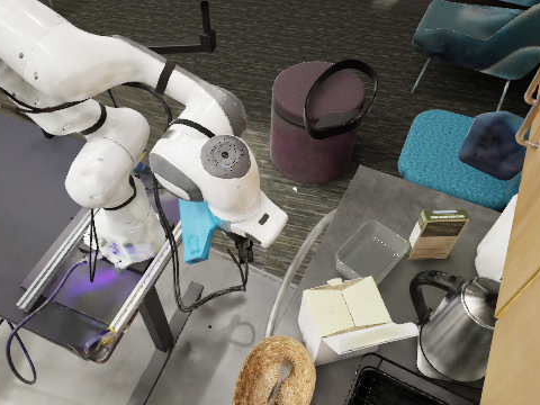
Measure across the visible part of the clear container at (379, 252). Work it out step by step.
Real size ≈ 13.1 cm
Edge pixels: (351, 237), (389, 270)
Size in the image = √((389 − 351)² + (270 − 237)²) = 50 px
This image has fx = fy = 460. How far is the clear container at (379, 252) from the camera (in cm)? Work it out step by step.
Distance = focal length × real size / size in the image = 460 × 13.1 / 50 = 120.5 cm
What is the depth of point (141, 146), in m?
1.02
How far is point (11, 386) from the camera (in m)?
1.89
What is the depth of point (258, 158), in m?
2.68
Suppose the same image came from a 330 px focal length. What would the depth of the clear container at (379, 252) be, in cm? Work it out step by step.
Distance = focal length × real size / size in the image = 330 × 13.1 / 50 = 86.5 cm
